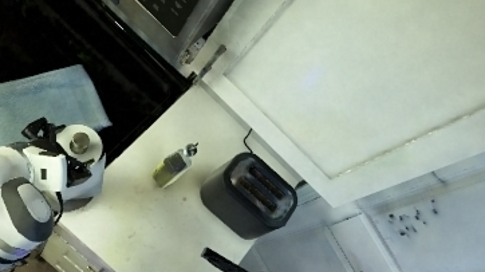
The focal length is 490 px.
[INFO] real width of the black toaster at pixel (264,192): 25 centimeters
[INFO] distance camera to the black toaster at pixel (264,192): 138 centimeters
